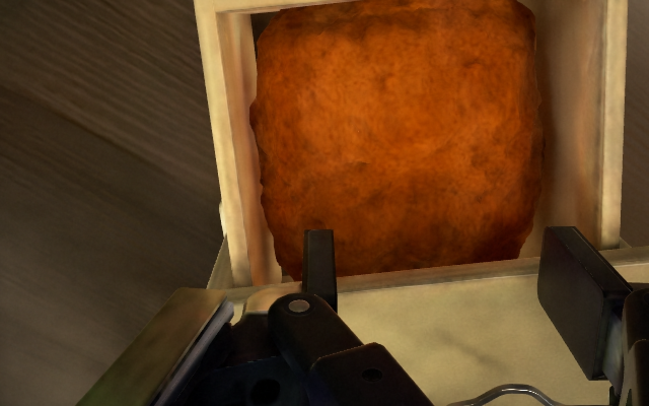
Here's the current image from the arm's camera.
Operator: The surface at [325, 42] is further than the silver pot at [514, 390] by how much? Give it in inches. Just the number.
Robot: 1.5
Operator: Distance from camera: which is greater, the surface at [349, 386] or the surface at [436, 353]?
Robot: surface at [436, 353]
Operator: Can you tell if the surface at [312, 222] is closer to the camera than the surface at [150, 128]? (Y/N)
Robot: Y
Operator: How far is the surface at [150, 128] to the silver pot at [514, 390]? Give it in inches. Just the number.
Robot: 7.2
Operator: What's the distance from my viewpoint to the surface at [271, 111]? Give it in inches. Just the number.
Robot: 8.2
